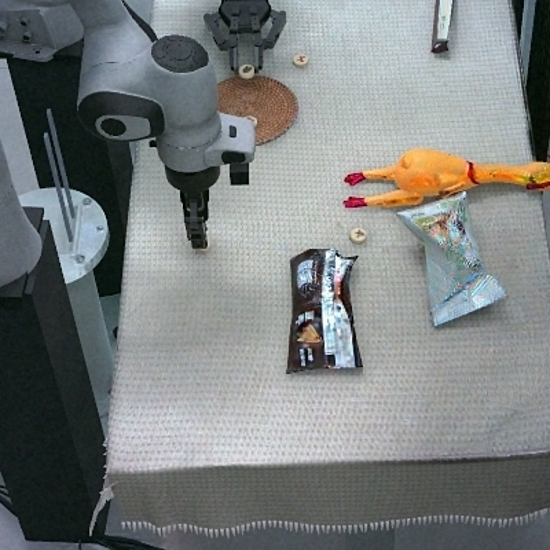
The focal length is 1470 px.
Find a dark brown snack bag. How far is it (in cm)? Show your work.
Location: (319, 288)
Edge pixels: (291, 311), (351, 309)
Size in the image = sqrt((351 - 291)^2 + (311 - 309)^2) = 60 px
True size: about 8.4 cm
Depth = focal length * true size / size in the image = 1470 * 8.4 / 60 = 205.8 cm
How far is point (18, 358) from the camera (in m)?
2.206
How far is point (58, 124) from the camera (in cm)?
252.9
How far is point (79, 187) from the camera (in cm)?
265.1
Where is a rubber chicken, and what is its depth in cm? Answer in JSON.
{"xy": [428, 164], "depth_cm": 214.0}
